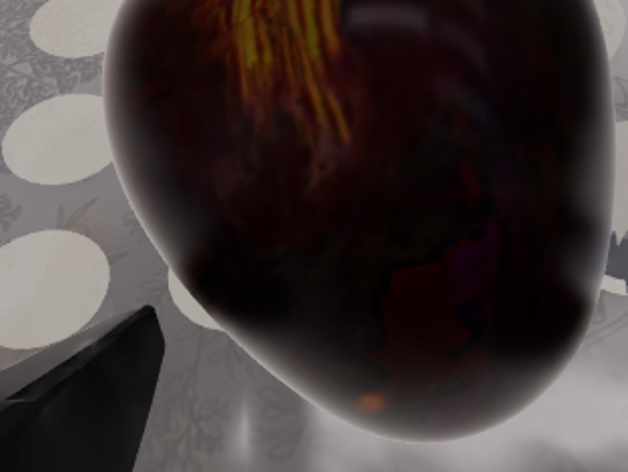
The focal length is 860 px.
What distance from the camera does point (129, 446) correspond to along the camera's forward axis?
143 mm

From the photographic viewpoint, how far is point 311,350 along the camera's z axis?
0.110 metres

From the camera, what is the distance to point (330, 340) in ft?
0.353

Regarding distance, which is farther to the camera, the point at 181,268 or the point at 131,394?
the point at 131,394

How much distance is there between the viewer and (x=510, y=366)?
114mm

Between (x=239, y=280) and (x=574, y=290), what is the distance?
0.045 metres

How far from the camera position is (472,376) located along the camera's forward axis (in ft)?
0.367

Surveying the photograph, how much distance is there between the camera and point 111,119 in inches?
4.61

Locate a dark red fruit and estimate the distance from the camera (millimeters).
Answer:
[400, 95], 95 millimeters

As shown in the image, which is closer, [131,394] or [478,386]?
[478,386]

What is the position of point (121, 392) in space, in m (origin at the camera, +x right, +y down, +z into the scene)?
(-0.030, 0.024, 0.137)

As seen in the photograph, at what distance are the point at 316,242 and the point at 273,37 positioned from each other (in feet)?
0.078

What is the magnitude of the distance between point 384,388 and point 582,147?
4.1 cm

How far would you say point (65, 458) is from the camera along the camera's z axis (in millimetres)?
117

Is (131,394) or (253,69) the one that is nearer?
(253,69)

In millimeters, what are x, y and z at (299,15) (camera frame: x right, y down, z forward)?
(-2, -25, 97)

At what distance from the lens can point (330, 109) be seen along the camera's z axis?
95 mm
